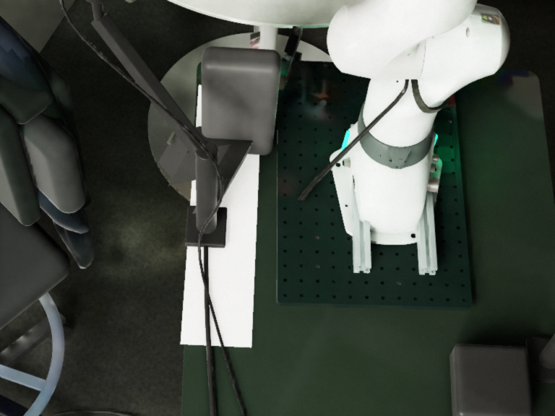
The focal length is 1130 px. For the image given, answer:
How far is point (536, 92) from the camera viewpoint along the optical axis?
1981mm

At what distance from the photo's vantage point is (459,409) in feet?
5.415

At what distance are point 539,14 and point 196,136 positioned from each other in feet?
6.687

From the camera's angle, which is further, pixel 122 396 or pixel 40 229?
pixel 122 396

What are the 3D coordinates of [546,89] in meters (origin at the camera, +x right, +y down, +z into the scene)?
(0.770, -0.338, 3.240)

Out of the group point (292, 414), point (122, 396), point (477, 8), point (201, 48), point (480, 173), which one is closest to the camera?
point (477, 8)

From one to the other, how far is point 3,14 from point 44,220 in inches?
21.28

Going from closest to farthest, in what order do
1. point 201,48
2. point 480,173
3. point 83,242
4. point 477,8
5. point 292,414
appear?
point 477,8 → point 292,414 → point 480,173 → point 83,242 → point 201,48

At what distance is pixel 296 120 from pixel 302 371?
44.0cm

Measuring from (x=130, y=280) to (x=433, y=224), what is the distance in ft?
4.161

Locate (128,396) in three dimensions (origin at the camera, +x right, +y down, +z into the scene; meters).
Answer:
(-0.361, 0.457, 2.751)

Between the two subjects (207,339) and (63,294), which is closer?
(207,339)

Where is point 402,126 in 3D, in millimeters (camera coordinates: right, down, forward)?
(186, -122, 1687)

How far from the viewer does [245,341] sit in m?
1.731

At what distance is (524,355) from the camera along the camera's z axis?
1.693 meters

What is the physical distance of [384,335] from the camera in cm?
175.0

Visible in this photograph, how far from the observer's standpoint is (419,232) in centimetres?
179.6

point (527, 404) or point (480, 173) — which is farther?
point (480, 173)

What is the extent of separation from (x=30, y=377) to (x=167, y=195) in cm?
78.6

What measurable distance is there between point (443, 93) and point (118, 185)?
5.107ft

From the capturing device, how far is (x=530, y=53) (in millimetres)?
3297

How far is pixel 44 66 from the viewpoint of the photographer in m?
1.761

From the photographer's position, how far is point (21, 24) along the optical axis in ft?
9.885
